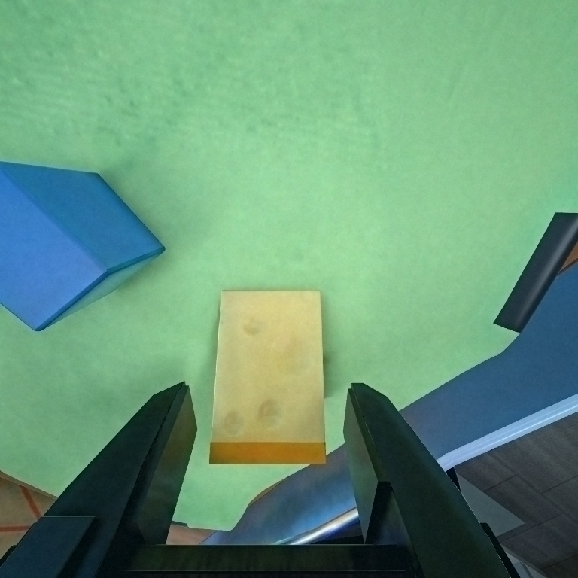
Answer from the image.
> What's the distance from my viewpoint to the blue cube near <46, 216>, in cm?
About 5.1 centimetres.
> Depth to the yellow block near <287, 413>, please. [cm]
Around 7.6 centimetres.
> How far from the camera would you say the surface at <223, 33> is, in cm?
Its depth is about 6.2 centimetres.
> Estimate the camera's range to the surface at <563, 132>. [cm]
7.0 centimetres, roughly.
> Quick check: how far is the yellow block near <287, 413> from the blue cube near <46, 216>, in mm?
80 millimetres
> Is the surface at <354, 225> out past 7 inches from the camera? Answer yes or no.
no
